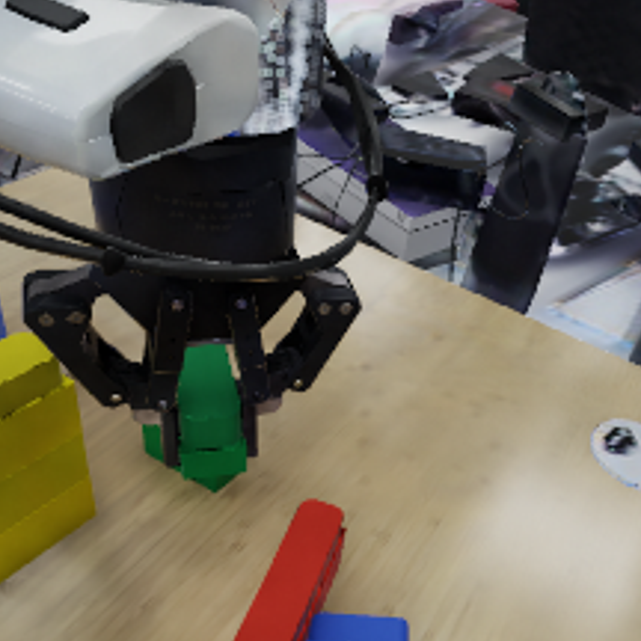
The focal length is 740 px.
Query: Depth order question: does the spot at pixel [283, 624] come after the spot at pixel [143, 111] going away from the camera? Reply YES or NO.
Result: YES
Query: Depth estimate for the spot at pixel [580, 571], please. Answer in inches.
Result: 19.8
Query: what depth is the spot at pixel [63, 500] at
Answer in inches.
Result: 19.1
